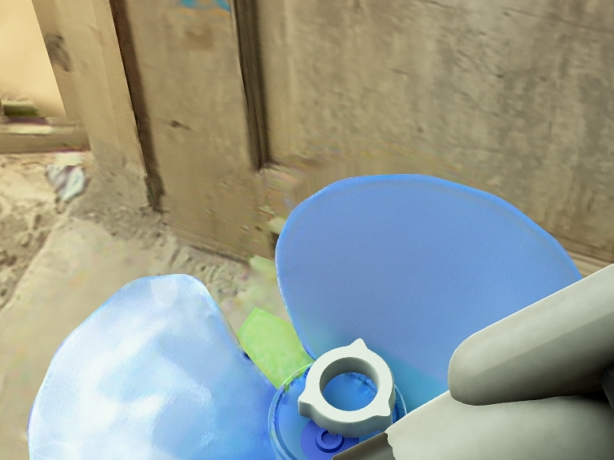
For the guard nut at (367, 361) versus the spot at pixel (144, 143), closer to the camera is the guard nut at (367, 361).
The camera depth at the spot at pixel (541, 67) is 1.2 m.
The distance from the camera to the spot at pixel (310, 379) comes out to 0.8 m.
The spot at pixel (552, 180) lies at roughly 1.3 m from the camera.
